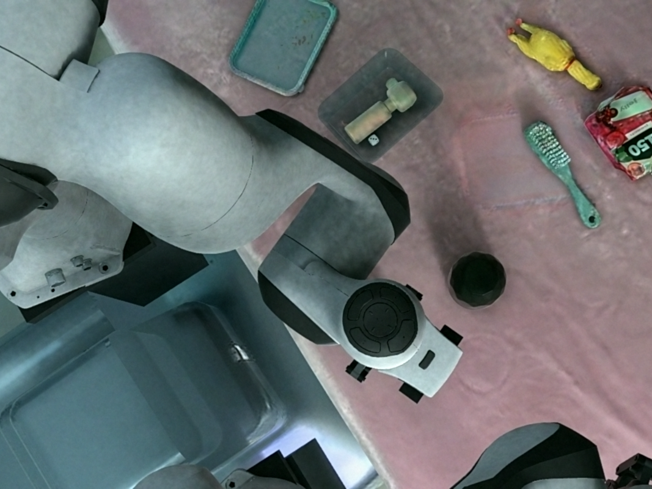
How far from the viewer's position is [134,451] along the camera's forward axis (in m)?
1.099

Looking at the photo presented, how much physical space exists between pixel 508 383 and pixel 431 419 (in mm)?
113

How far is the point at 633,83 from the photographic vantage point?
115.5cm

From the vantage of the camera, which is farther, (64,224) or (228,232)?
(64,224)

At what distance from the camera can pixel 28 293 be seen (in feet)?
3.765

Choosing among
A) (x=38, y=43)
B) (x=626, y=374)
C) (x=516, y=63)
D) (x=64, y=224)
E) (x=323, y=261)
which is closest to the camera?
(x=38, y=43)

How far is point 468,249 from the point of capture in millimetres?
1134

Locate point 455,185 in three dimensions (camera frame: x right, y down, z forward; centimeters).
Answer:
(18.0, -8.2, 115.0)

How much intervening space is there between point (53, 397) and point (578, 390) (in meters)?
0.700

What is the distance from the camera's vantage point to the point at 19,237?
84.3cm

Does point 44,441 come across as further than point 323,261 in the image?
Yes

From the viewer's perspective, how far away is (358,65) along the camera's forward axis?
46.85 inches

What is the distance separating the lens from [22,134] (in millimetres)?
509

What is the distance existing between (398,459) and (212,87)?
58.4cm

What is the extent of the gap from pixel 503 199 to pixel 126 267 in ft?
1.828

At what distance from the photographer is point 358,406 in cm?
111.2

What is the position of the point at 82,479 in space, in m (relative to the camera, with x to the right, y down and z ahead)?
(-0.321, 0.310, 1.099)
